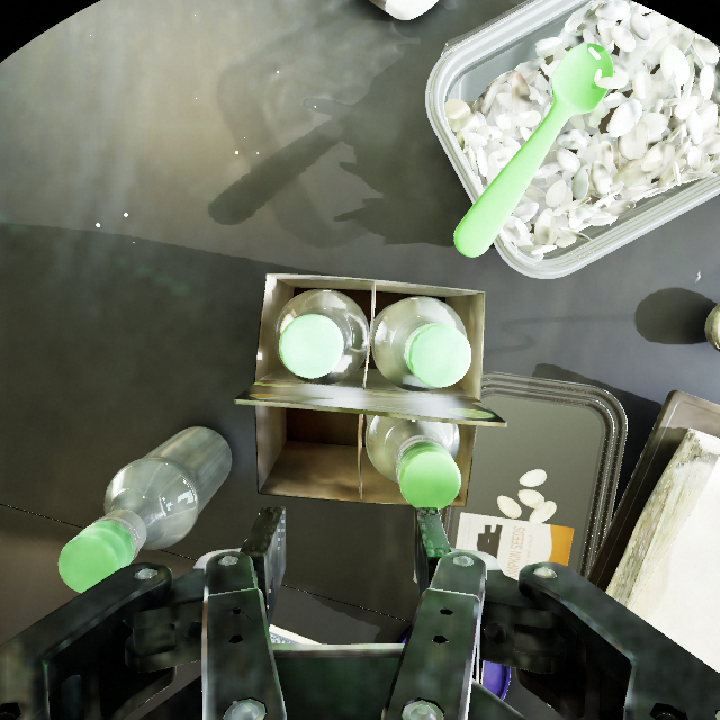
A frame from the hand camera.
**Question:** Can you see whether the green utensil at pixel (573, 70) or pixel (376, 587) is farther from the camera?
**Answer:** Pixel (376, 587), by depth.

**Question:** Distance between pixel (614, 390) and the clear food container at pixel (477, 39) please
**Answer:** About 24.8 centimeters, straight-line.

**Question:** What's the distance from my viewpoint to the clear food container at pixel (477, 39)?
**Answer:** About 29.5 centimeters.

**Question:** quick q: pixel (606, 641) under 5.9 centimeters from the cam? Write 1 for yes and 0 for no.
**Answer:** 0

